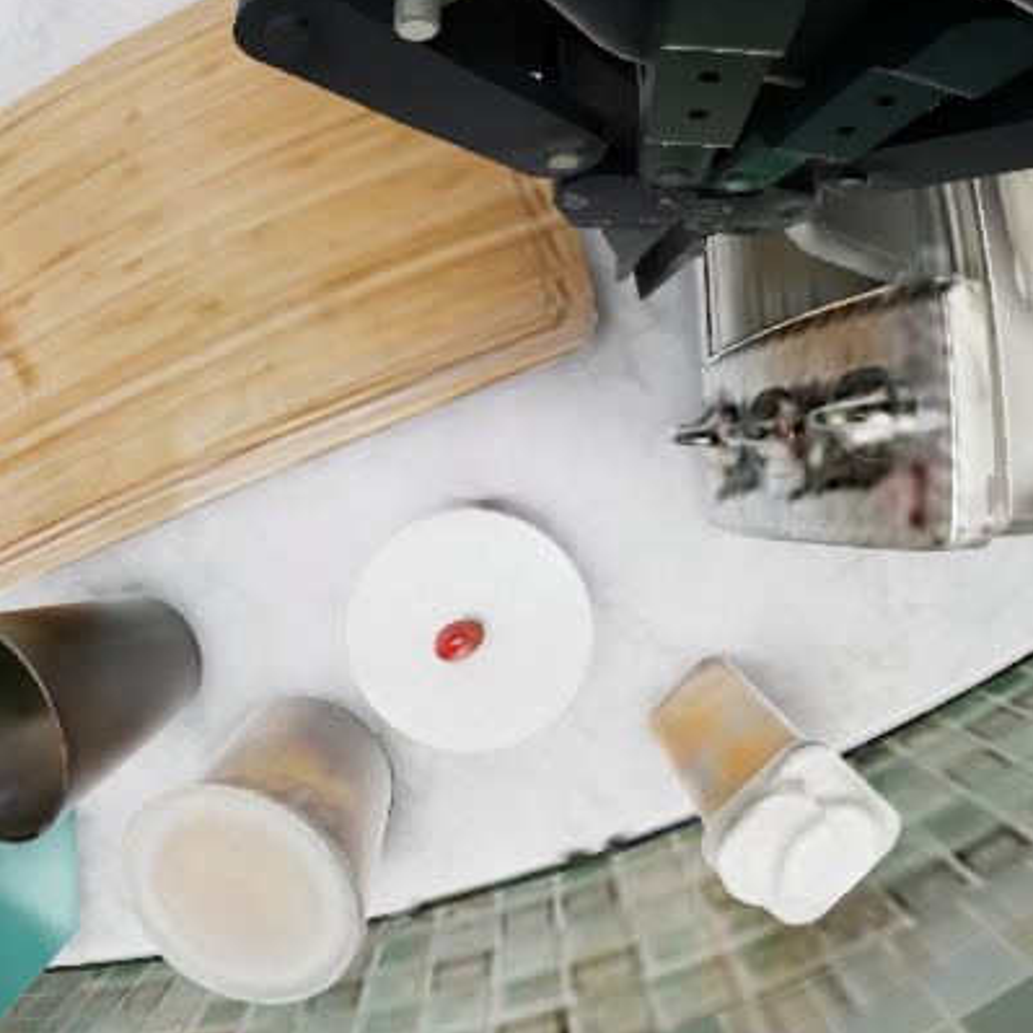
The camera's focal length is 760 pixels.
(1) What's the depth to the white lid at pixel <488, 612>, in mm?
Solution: 334 millimetres
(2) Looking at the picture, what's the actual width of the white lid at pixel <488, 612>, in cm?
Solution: 11.1 centimetres
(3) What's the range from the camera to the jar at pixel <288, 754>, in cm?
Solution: 31.1 centimetres
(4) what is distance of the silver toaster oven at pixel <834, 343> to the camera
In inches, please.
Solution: 9.3 inches
